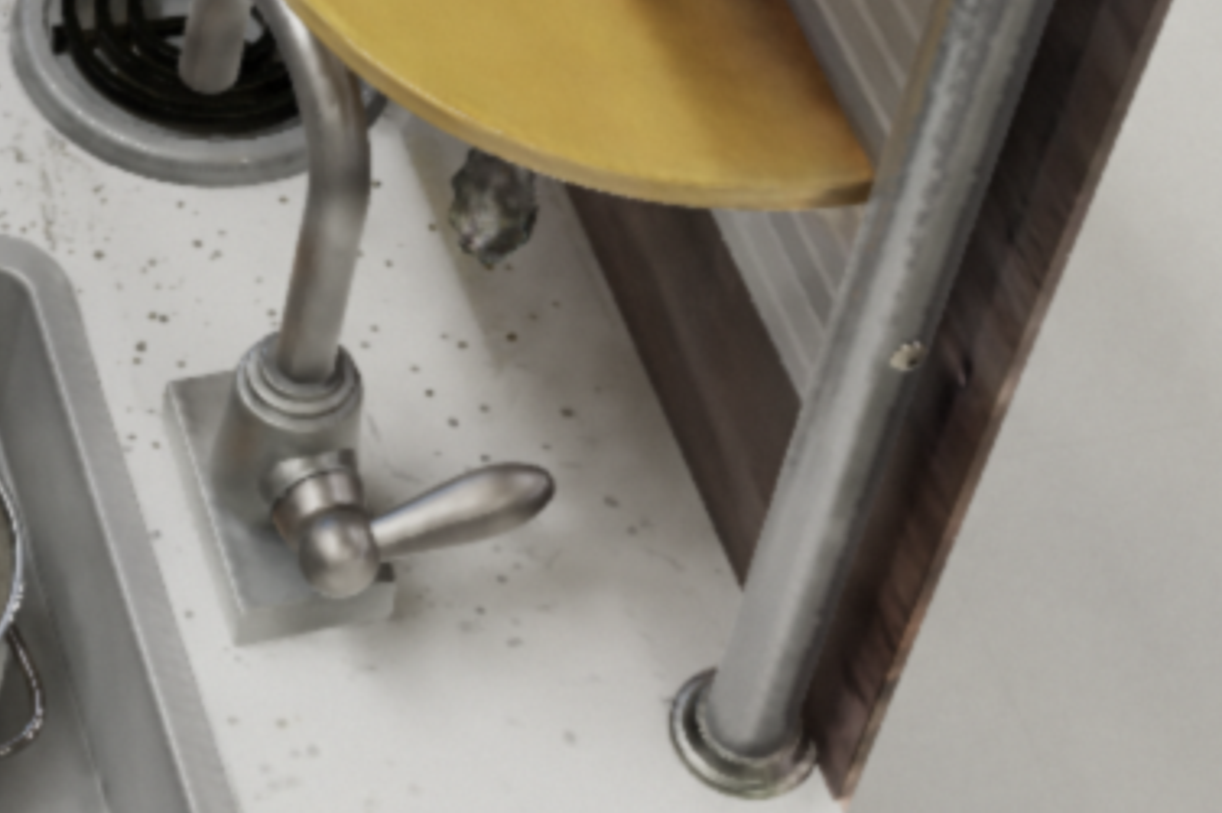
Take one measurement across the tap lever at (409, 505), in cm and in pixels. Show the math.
Actual size ≈ 7.3 cm
Endpoints: (292, 552), (520, 461)
Size in pixels = √((520 − 292)² + (552 − 461)²) = 245 px
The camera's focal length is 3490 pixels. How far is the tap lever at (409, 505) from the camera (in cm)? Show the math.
Depth = focal length × actual size / size in pixels = 3490 × 7.3 / 245 = 104.0 cm
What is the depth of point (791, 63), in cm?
90.5
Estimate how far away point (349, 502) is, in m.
1.035
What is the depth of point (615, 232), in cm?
115.2
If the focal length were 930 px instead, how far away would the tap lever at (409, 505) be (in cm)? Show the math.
Depth = focal length × actual size / size in pixels = 930 × 7.3 / 245 = 27.7 cm
